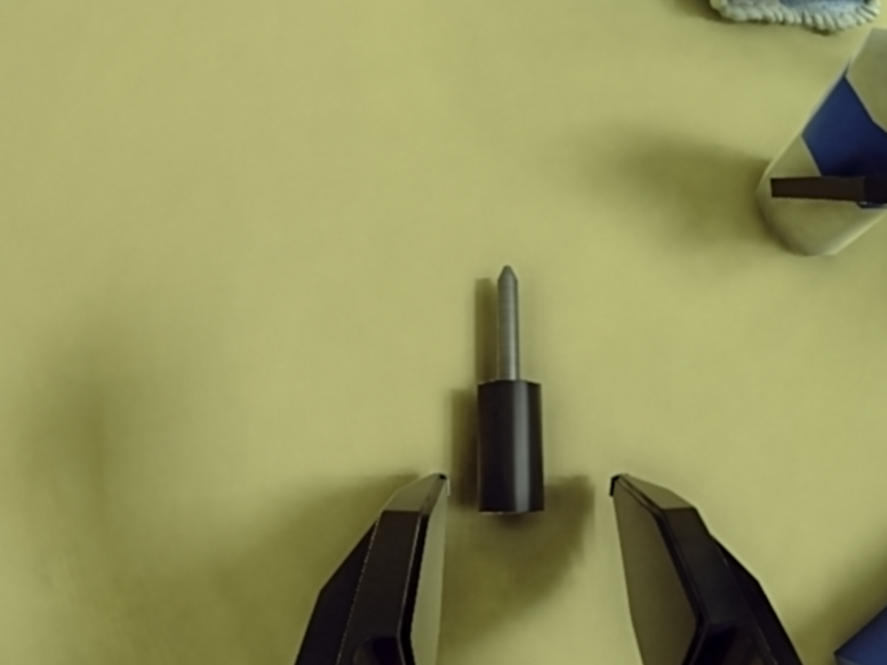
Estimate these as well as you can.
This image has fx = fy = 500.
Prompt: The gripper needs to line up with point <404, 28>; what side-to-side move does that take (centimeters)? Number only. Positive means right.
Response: -4.2

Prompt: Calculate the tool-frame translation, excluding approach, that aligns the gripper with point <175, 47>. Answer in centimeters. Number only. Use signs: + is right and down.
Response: [-14.9, -14.0]

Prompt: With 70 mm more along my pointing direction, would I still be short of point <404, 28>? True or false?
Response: true

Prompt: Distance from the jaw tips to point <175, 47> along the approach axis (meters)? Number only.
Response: 0.104

